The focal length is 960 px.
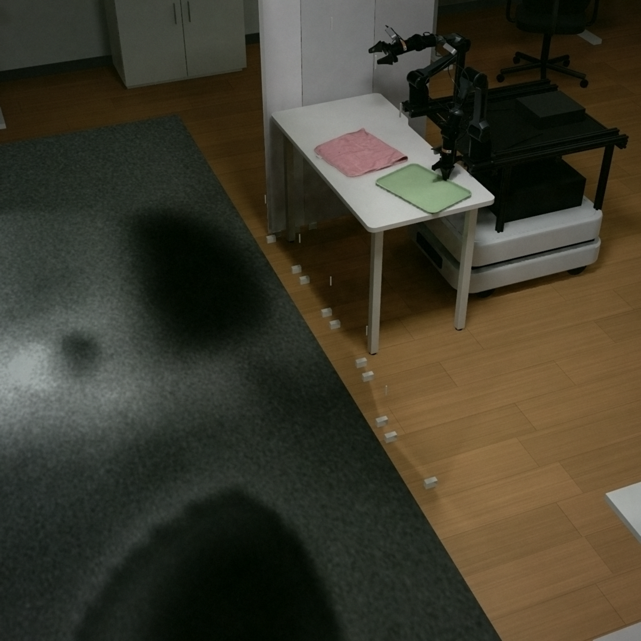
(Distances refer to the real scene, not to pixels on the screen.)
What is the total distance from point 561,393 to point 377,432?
87.2cm

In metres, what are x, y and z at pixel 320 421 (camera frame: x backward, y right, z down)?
(-4.169, -0.001, 0.438)

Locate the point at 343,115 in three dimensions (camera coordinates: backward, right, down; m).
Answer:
(-4.839, 0.115, -1.032)

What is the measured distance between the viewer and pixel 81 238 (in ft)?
17.451

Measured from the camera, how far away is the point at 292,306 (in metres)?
4.819

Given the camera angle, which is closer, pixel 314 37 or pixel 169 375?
pixel 169 375

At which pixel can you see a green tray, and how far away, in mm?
(413, 189), 4256 mm

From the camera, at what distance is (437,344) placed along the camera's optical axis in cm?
458.6

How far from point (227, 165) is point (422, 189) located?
2.050m

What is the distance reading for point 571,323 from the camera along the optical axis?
4.709 m

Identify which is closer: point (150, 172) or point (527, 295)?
point (527, 295)

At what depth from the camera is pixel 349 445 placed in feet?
13.300

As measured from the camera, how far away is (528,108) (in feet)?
15.377

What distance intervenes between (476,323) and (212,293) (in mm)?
1346

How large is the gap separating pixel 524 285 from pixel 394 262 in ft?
2.278

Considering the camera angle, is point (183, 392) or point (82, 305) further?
point (82, 305)

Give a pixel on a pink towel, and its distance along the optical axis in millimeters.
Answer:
[342, 150], 4522 millimeters

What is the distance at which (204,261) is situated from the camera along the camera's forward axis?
5.137 m

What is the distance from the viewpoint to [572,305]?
4.828 meters
